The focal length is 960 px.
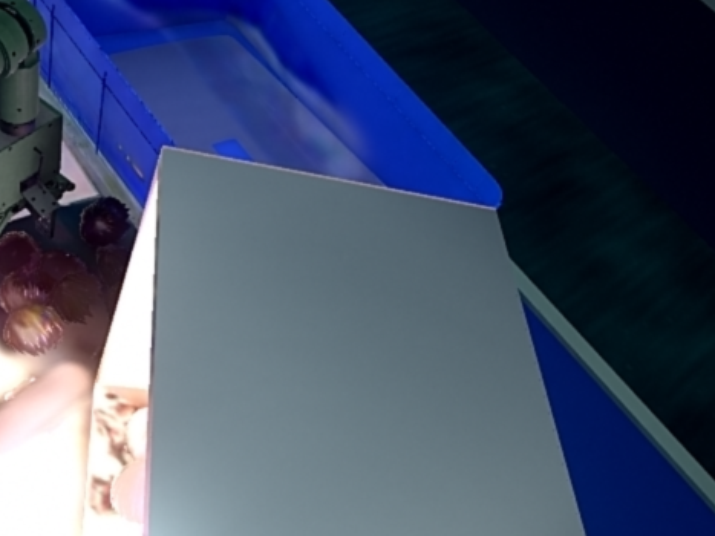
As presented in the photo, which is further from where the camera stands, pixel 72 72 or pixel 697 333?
pixel 697 333

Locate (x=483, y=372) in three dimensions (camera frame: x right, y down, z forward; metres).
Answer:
(0.105, 0.087, 0.805)

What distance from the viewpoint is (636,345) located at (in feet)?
4.918

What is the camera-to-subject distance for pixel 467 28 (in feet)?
6.383

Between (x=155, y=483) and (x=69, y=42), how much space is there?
2.765 feet

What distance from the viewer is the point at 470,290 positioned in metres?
0.865

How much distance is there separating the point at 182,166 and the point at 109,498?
392 mm

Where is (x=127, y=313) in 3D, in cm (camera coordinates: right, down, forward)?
(-24.1, 4.7, 101.1)

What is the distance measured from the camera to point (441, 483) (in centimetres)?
71.8

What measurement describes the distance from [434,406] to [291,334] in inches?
4.96

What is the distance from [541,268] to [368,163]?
0.323 meters

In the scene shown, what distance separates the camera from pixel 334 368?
29.62 inches

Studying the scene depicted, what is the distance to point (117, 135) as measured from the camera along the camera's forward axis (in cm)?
128.8

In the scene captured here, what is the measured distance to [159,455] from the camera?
2.137 ft

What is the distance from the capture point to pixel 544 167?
67.82 inches

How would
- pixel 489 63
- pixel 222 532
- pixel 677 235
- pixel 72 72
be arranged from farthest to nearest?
pixel 489 63 > pixel 677 235 > pixel 72 72 > pixel 222 532

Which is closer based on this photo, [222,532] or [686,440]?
[222,532]

